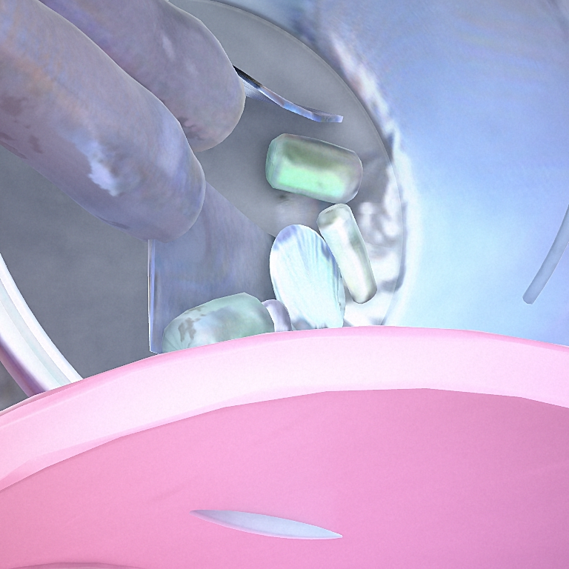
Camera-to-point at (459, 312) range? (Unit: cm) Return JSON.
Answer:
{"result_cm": 47.0}
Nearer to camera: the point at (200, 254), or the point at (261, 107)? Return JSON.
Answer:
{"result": "point at (200, 254)"}
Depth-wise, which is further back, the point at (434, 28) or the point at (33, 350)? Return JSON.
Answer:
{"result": "point at (434, 28)"}
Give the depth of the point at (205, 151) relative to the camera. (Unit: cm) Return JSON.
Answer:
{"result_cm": 50.7}
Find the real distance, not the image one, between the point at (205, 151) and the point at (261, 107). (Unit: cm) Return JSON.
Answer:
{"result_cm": 2.4}
